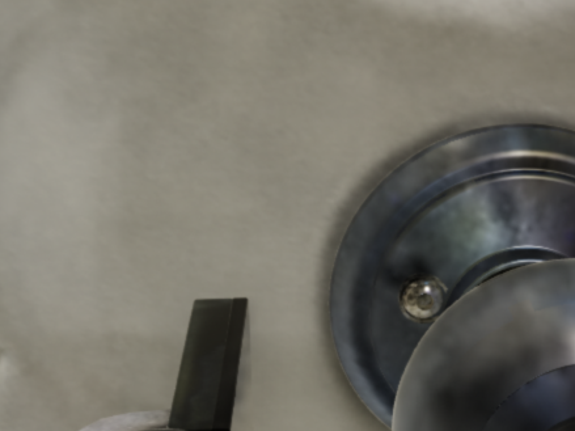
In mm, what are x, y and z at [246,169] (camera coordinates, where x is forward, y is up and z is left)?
(205, 8, 7)

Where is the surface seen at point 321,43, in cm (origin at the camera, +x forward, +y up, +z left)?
(19.7, 3.0, -0.6)

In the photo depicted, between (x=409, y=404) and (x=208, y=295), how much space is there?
0.205ft

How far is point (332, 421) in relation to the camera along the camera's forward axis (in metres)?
0.222

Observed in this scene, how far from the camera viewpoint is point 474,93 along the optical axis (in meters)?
0.200

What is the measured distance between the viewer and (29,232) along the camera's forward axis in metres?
0.210

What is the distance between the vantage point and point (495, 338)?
0.154 meters

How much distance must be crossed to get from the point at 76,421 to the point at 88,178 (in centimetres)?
4.9

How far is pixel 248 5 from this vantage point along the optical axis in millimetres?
195

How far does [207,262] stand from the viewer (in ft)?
0.694

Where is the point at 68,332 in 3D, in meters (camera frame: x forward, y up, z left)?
(0.216, -0.022, 0.041)

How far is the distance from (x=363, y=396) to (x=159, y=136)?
2.47 inches

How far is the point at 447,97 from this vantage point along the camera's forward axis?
200mm

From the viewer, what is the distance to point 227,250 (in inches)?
8.29

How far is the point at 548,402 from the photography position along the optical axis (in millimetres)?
152
